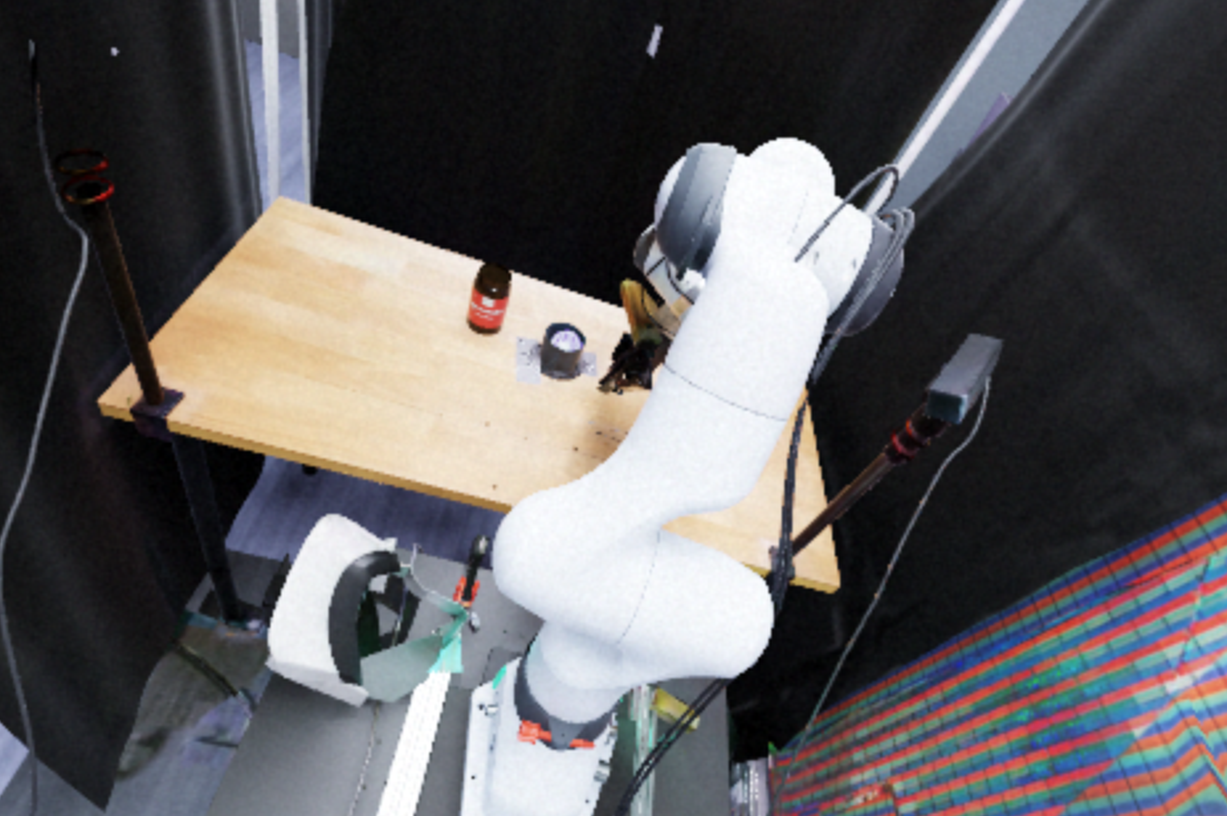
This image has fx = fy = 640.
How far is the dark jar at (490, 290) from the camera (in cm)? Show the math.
Actual size ≈ 13.8 cm
Endpoints: (482, 334), (496, 262)
Size in pixels = √((496 − 482)² + (334 − 262)²) = 73 px
Distance from the camera = focal length × actual size / size in pixels = 640 × 13.8 / 73 = 121.0 cm
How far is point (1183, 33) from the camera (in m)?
0.898
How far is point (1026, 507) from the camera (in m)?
1.015
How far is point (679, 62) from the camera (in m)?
1.333
